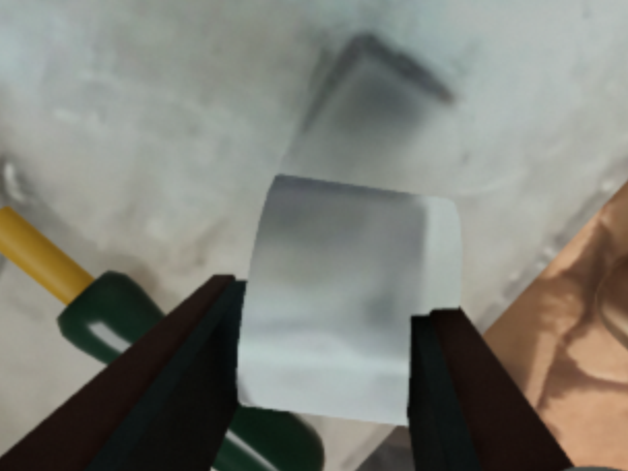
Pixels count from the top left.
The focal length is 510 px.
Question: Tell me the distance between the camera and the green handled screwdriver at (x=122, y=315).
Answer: roughly 15.4 centimeters

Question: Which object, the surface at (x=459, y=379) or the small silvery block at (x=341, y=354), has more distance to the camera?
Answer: the small silvery block at (x=341, y=354)

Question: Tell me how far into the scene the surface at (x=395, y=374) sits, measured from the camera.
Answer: roughly 8.3 centimeters

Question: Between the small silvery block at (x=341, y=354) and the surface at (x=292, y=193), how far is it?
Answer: roughly 2.9 centimeters

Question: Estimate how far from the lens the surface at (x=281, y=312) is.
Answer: roughly 8.2 centimeters

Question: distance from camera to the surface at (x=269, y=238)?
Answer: roughly 8.4 centimeters

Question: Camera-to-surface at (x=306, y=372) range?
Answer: roughly 8.4 centimeters

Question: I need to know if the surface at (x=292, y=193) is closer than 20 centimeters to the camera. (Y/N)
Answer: Y

